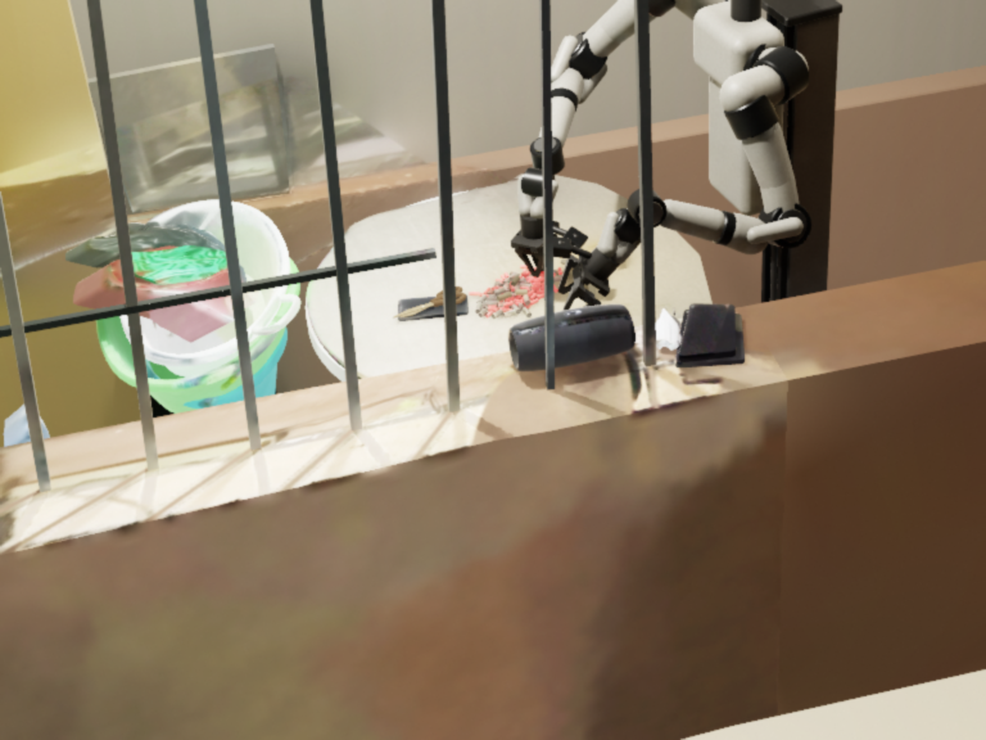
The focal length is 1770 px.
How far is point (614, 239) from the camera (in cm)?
334.7
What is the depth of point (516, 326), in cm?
315.0
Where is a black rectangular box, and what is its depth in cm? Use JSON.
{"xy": [711, 338], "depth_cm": 319.3}
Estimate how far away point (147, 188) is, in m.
3.905
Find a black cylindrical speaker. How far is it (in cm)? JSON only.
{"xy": [586, 341], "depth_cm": 314.1}
